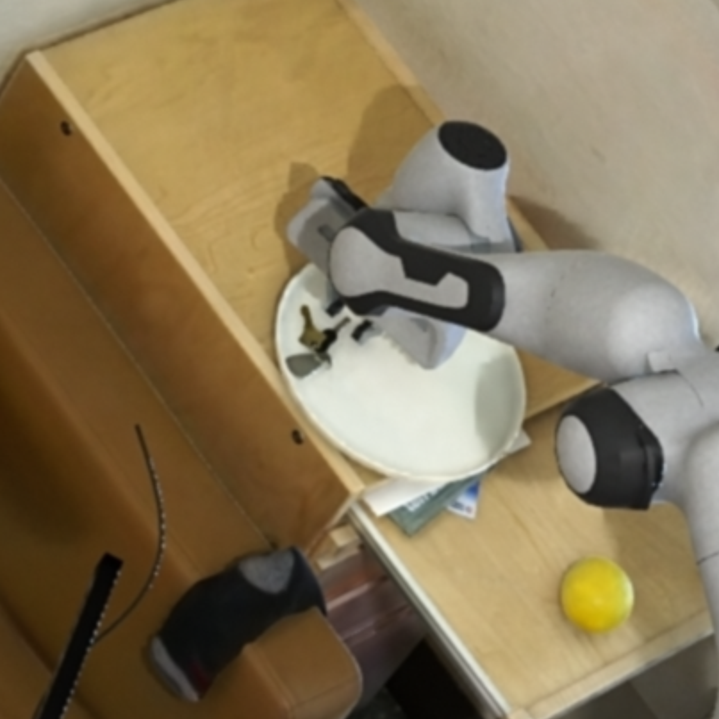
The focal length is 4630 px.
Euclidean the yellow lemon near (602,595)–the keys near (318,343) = 0.4 meters.
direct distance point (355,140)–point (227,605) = 0.6 meters.
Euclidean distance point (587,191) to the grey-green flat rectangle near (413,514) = 0.5 meters.
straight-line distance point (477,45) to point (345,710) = 0.8 meters.
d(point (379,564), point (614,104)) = 0.6 meters.
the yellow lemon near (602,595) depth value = 4.4 meters.
